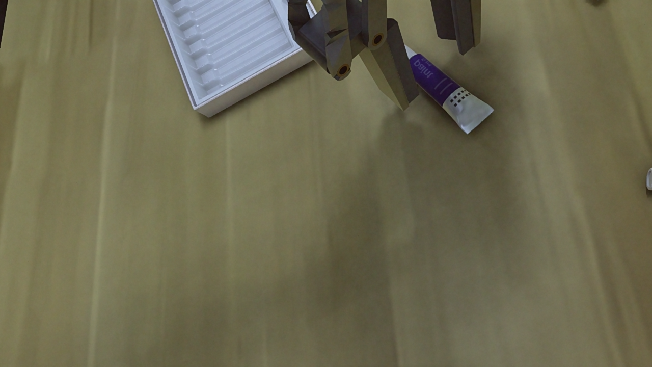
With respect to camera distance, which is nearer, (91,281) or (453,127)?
(453,127)

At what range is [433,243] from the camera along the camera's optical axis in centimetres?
26.1

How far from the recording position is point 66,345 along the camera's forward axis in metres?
0.303

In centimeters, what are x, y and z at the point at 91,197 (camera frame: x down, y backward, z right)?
(0.9, -33.3, -15.4)

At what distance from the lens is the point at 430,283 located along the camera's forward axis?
10.05 inches

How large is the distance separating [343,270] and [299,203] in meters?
0.047

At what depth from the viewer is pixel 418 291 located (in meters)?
0.256

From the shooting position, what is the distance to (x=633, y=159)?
24.6cm

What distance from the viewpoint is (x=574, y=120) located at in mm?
260

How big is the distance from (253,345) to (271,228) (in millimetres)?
64

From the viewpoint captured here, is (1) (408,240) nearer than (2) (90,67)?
Yes

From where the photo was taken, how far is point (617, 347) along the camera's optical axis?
0.224 m

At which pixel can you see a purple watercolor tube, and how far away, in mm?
(476, 109), 270 mm

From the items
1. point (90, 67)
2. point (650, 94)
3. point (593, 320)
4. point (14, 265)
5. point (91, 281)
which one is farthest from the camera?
point (90, 67)

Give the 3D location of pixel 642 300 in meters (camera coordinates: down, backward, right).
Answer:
(0.052, -0.227, 0.141)

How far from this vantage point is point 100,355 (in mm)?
295

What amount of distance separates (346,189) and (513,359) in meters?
0.119

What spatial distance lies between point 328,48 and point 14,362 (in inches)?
10.86
